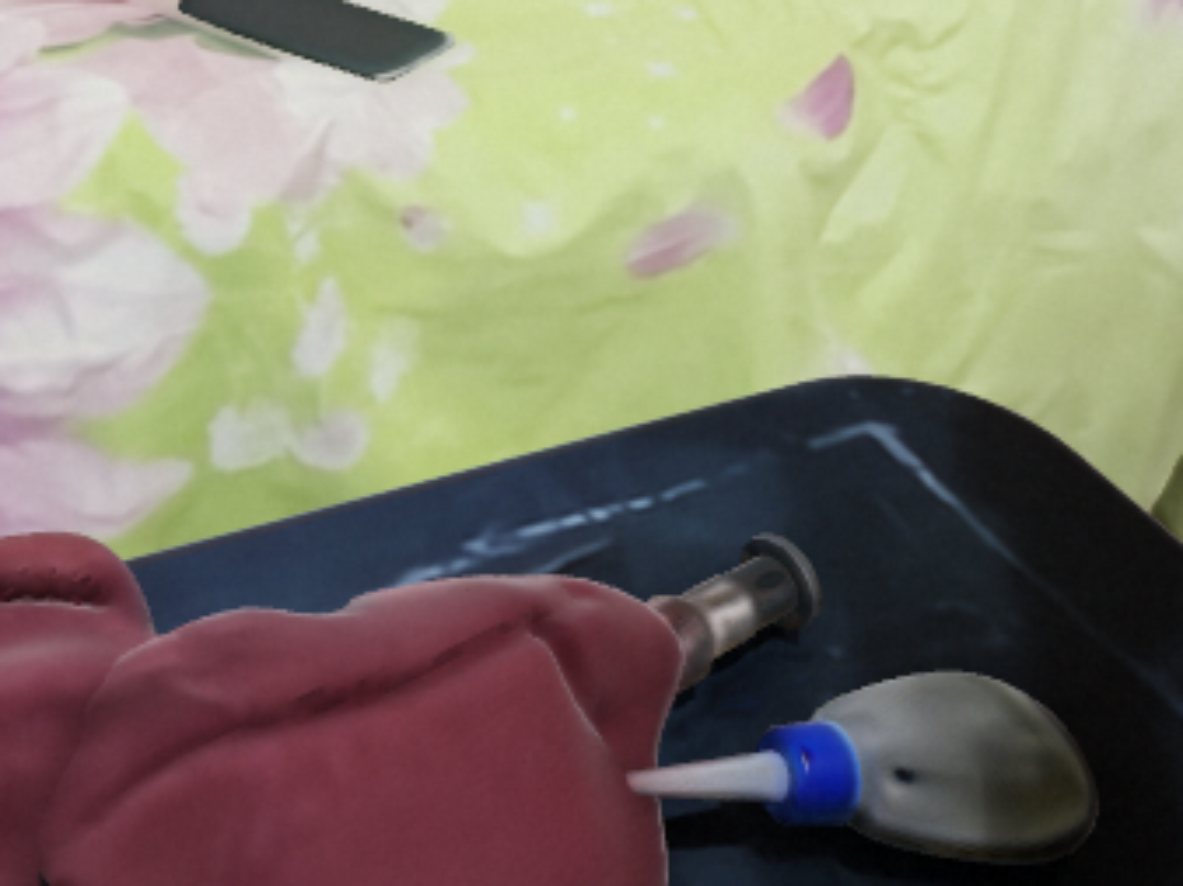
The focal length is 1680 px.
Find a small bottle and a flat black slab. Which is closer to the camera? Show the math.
Small bottle: pixel (1016, 765), depth ≈ 27.2 cm
Flat black slab: pixel (264, 8), depth ≈ 91.0 cm
Compare the depths: 27.2 < 91.0
Answer: small bottle
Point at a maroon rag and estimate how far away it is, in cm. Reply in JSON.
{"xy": [215, 824], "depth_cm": 22.6}
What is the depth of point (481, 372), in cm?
87.4
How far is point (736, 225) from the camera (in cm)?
90.1
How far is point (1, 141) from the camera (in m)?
0.766
